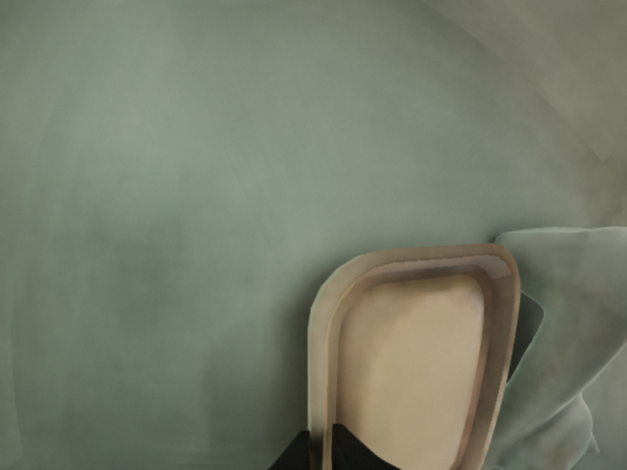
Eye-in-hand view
### how far away is the surface at (355, 117) from the camera in this shot
[m]
0.115

### Could you estimate how far the surface at (187, 91) is from the camera? [m]
0.093

### What depth would a depth sensor at the camera report for the surface at (290, 111)? [m]
0.107

### Along the viewing direction, how far away is the surface at (602, 31)? [m]
0.089

### Hey, which is nearer the camera, the surface at (509, 7) or the surface at (18, 334)?
surface at (18, 334)

